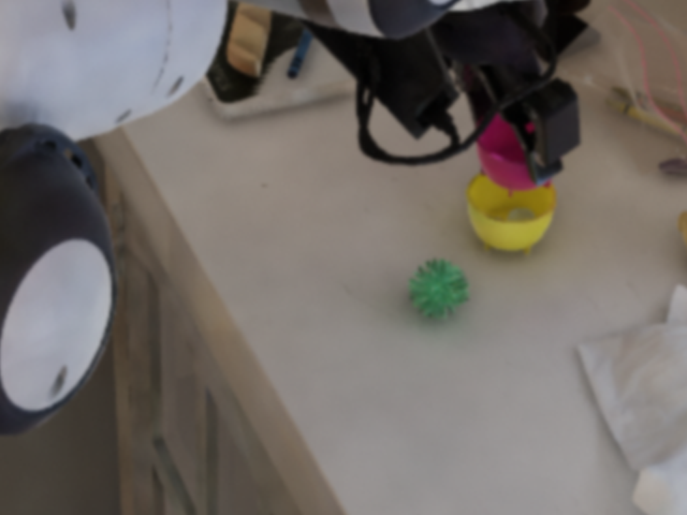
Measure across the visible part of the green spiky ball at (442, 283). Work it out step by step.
Actual size ~ 3.4 cm
Opposite edges: (420, 306), (458, 268)
Size in pixels = sqrt((458 - 420)**2 + (306 - 268)**2) = 54 px
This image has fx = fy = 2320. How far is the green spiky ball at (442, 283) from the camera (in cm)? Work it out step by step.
Distance from the camera = focal length * actual size / size in pixels = 2320 * 3.4 / 54 = 146.1 cm
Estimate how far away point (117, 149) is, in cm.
163.3
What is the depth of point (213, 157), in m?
1.589
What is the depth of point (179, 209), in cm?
154.4
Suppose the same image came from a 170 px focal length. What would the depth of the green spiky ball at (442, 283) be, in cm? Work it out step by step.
Distance from the camera = focal length * actual size / size in pixels = 170 * 3.4 / 54 = 10.7 cm
